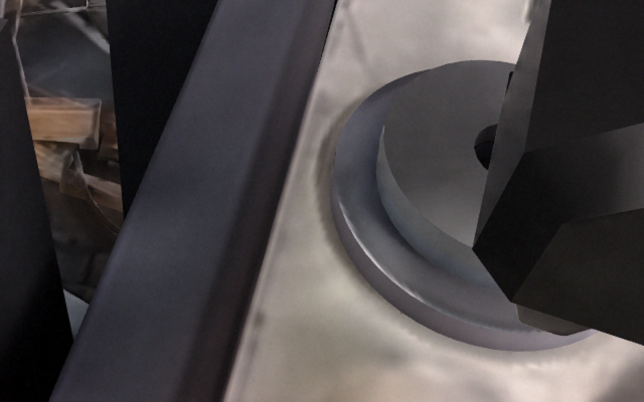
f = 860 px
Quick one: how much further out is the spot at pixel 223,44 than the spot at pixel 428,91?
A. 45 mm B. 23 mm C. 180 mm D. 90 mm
D
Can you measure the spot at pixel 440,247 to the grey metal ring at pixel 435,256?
5 mm.
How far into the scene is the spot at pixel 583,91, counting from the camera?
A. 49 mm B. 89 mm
B
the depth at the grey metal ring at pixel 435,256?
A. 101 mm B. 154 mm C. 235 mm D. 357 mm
C
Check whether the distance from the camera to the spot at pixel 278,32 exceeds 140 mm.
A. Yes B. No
A
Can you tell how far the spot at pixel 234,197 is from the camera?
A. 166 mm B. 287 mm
B
